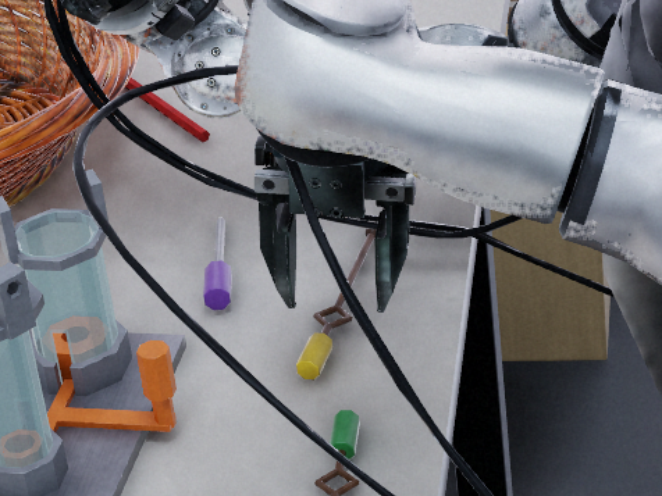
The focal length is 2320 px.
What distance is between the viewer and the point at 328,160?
3.121 ft

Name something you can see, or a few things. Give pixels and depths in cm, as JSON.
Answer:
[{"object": "purple cylinder", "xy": [217, 298], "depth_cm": 131.9}, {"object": "yellow cylinder", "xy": [309, 360], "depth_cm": 125.5}, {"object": "pencil", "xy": [155, 100], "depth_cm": 152.9}]

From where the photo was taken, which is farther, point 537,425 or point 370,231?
point 537,425

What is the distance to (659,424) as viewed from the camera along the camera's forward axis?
2.443 m

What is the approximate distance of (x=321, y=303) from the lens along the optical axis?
4.345 feet

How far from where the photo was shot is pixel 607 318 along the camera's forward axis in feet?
8.378

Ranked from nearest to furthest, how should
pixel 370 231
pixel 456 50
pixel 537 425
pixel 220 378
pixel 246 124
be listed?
pixel 456 50 → pixel 220 378 → pixel 370 231 → pixel 246 124 → pixel 537 425

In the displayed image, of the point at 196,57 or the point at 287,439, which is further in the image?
the point at 196,57

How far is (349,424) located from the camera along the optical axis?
3.954 feet

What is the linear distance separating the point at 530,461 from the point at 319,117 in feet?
5.028

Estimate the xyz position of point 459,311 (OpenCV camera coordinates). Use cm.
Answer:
(7.2, 3.6, 130.3)

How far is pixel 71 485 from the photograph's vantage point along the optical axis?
1.194 m

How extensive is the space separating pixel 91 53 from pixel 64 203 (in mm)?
120

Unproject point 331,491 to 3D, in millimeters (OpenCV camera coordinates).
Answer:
(0, 122, 1169)

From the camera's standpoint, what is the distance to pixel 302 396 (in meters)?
1.252

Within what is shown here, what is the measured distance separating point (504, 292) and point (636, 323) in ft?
4.780

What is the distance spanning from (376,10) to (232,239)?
0.476m

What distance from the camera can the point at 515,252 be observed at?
132.6cm
